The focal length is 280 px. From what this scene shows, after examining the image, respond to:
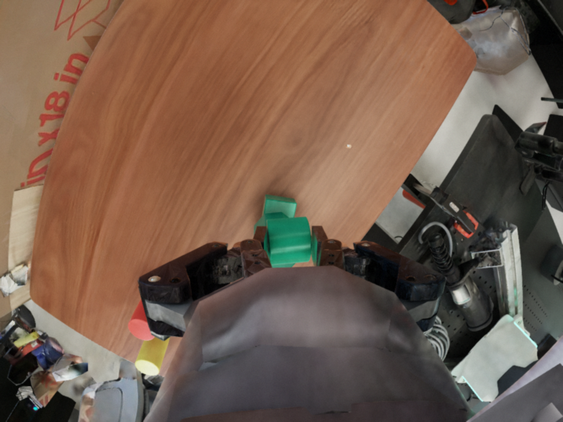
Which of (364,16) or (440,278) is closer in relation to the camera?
(440,278)

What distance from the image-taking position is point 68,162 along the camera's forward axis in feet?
0.73

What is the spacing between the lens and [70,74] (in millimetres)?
197

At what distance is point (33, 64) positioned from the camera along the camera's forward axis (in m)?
0.15

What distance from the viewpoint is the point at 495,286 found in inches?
15.07

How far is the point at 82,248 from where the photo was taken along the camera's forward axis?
0.26m

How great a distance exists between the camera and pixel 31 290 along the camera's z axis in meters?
0.27

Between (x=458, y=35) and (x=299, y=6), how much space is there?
0.18 meters

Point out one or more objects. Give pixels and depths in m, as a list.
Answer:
- crumpled silver tape (15,279): 0.242 m
- green block (288,203): 0.245 m

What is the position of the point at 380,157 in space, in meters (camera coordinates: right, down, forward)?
(0.097, -0.052, 0.255)

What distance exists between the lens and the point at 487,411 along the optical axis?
0.034 ft

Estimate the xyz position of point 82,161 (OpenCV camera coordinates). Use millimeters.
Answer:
(-202, -50, 226)

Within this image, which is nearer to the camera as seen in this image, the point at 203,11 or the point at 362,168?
the point at 203,11

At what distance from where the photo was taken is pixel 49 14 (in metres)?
0.13

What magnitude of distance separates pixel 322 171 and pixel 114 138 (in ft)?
0.67

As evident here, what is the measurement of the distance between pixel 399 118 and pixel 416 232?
0.17 metres

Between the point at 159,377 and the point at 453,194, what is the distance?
3.183 ft

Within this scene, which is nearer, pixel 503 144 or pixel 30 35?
pixel 30 35
